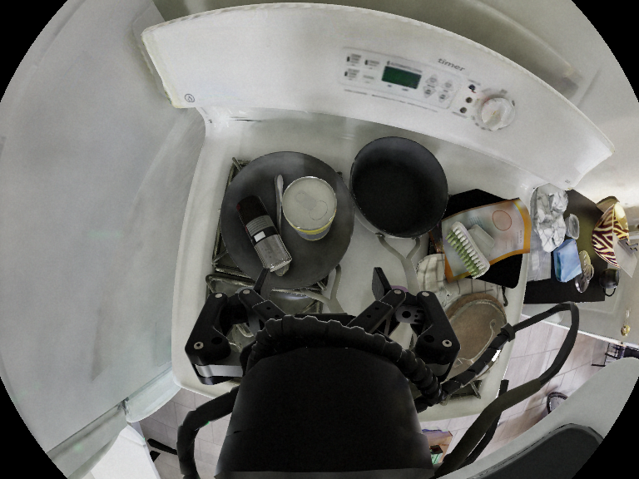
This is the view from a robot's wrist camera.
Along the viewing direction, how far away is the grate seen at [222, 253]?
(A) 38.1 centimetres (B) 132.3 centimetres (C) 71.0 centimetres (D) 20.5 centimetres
(A) 38.1 centimetres
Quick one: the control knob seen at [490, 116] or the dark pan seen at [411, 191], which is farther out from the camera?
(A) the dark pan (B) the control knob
(A) the dark pan
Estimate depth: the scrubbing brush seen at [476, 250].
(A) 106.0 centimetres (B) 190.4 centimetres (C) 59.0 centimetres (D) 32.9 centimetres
(D) 32.9 centimetres
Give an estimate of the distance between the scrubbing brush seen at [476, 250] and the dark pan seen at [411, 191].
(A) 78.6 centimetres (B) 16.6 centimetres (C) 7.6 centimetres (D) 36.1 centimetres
(B) 16.6 centimetres
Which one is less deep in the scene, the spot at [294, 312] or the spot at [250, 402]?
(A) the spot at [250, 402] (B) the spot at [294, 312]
(A) the spot at [250, 402]
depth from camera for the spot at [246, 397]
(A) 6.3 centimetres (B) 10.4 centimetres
(A) 6.3 centimetres
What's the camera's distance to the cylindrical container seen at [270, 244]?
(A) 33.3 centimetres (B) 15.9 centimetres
(A) 33.3 centimetres
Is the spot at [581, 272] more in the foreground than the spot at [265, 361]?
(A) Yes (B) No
(B) No
